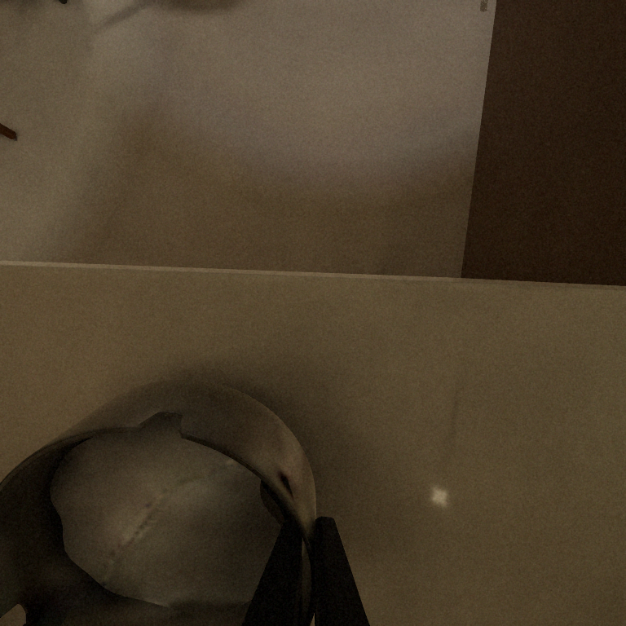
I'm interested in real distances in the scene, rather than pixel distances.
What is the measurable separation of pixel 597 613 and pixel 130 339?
23.3 cm

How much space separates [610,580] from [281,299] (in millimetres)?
187

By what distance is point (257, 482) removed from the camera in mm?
94

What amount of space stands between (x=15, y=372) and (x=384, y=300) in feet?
0.480

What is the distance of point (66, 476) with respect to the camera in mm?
93

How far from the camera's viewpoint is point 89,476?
0.094 meters

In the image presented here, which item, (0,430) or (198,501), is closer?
(198,501)

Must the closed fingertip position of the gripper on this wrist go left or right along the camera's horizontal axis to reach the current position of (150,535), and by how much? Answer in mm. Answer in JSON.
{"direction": "left", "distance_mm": 49}

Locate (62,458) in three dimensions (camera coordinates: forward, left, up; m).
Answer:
(0.095, 0.074, -0.043)

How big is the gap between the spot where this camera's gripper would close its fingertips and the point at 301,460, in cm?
1.9

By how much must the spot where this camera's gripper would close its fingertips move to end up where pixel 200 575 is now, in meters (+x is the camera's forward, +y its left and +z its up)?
(0.013, 0.034, -0.022)

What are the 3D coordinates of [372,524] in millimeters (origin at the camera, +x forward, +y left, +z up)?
(137, -25, -90)

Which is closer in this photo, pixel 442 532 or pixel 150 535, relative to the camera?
pixel 150 535

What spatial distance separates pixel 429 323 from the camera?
0.121m

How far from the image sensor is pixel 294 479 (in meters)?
0.082

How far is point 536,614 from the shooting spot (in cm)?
14.4

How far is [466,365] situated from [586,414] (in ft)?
0.172

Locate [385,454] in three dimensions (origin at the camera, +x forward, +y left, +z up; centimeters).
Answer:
(13.1, -2.9, -5.7)

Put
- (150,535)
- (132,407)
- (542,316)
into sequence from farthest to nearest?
(542,316) > (150,535) > (132,407)

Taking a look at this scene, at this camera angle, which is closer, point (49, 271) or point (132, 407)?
point (132, 407)

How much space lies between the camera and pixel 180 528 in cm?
9.9

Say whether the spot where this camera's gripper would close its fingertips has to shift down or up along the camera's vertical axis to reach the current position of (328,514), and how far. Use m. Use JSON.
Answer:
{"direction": "down", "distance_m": 0.024}

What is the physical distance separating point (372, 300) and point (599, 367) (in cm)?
9.2

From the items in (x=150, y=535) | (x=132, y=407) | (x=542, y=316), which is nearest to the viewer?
(x=132, y=407)

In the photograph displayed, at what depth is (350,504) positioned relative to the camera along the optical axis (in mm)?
135

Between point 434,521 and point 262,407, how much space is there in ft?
0.319

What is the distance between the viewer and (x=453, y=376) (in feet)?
0.410
